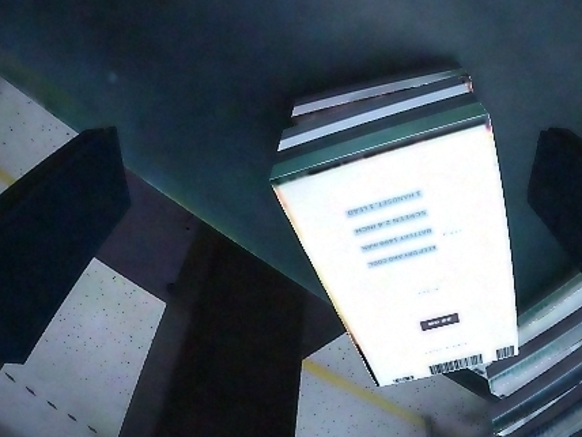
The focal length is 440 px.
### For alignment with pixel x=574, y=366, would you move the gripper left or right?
Should be right.

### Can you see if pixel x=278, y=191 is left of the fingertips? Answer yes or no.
Yes.

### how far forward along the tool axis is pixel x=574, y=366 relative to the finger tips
9.0 cm ahead.

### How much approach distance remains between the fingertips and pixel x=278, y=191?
6.9 cm in the pointing direction.

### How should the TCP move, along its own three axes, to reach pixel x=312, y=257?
In the end effector's own frame, reaching pixel x=312, y=257 takes a move of 0.4 cm left, 7.5 cm down and 7.2 cm forward.

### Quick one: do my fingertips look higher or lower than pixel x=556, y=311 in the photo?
In the photo, the fingertips appear higher than pixel x=556, y=311.

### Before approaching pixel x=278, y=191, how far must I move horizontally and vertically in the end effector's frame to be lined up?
Move the gripper 1.8 cm left and 4.1 cm down.

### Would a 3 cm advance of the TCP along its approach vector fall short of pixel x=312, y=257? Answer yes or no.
Yes.

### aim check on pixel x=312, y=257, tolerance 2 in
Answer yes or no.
No.

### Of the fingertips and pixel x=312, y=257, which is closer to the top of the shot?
The fingertips are closer to the top edge than pixel x=312, y=257.

